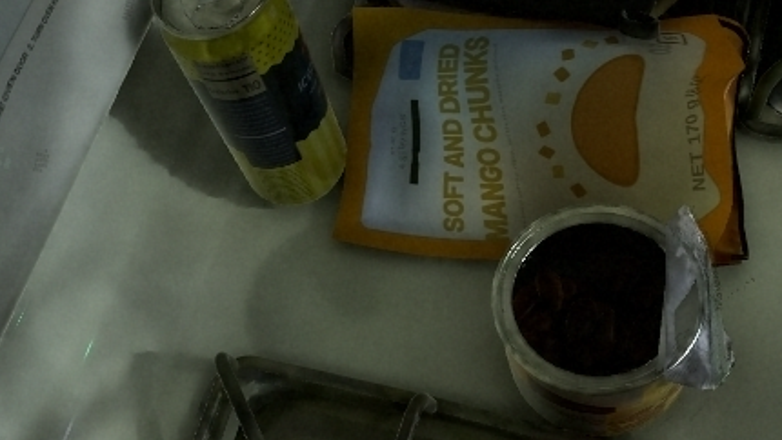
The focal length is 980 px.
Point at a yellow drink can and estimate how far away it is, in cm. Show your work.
Location: (197, 13)
Edges: (200, 98), (307, 45)
Apparent size = √((307 - 200)² + (98 - 45)²) = 119 px
Physical size ≈ 5.4 cm
Depth = focal length · physical size / apparent size = 980 · 5.4 / 119 = 44.5 cm
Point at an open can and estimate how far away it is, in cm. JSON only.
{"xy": [664, 377], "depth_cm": 38.5}
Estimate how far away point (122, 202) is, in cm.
50.4
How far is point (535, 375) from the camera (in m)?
0.389
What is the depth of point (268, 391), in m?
0.493
